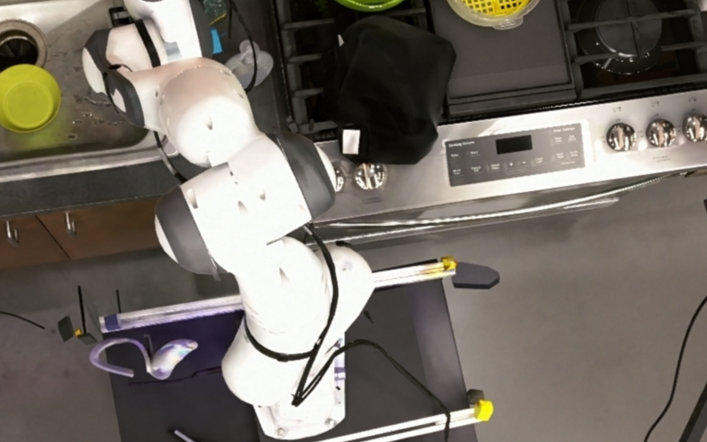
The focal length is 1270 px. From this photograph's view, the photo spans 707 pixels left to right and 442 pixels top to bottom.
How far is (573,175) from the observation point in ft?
7.26

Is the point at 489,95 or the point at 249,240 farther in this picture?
the point at 489,95

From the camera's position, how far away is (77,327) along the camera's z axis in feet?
9.76

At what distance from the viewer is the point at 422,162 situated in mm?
2169

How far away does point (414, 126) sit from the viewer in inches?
80.75

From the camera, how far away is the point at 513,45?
2.19 meters

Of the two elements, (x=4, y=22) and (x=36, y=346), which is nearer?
(x=4, y=22)

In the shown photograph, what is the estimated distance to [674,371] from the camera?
3112mm

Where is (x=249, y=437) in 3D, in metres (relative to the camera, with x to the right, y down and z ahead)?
(-0.172, 0.357, 2.102)

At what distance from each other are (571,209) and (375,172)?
854 mm

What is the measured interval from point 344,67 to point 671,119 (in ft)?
1.98

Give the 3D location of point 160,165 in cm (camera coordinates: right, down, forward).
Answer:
(-33.1, -9.5, 218.5)

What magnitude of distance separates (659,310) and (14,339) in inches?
61.13

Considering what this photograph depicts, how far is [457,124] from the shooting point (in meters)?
2.17

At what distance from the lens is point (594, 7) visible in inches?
89.21

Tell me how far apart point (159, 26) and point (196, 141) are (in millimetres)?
330
